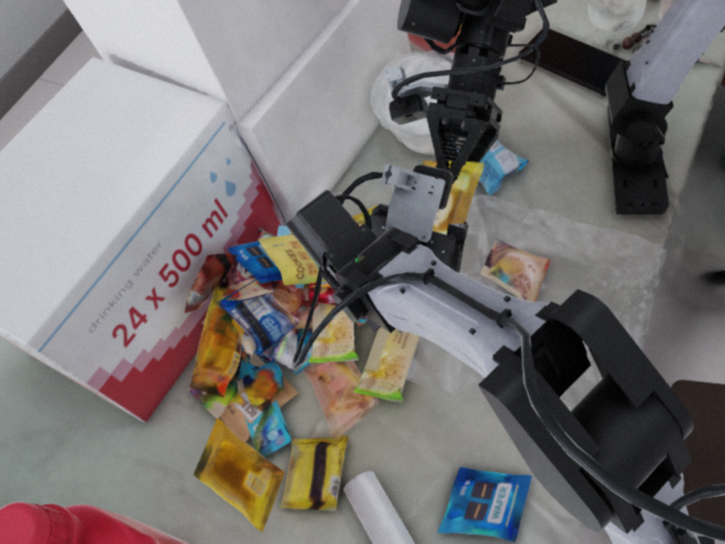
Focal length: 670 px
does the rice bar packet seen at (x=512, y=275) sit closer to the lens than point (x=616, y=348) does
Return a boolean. False
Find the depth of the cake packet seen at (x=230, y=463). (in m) ~0.818m
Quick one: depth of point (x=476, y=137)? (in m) ~0.740m
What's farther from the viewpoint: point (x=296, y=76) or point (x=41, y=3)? Point (x=41, y=3)
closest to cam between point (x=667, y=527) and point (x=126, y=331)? Point (x=667, y=527)
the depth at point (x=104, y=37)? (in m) ~0.874m
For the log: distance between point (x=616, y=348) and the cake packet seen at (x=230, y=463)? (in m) ~0.551m
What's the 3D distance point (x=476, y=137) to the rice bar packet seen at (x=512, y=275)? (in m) ~0.217m
